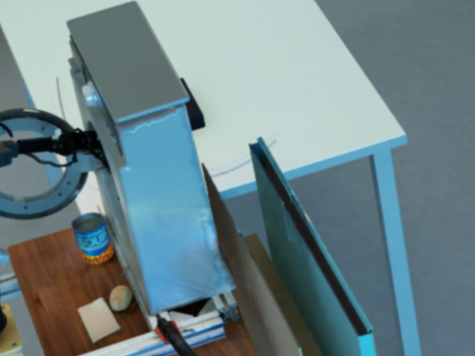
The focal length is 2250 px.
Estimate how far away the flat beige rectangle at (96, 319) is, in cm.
427.5
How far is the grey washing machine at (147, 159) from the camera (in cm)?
425.8
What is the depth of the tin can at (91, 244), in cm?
443.2
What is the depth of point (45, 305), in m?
4.381
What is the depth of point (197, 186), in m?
4.089
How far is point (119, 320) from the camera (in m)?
4.302
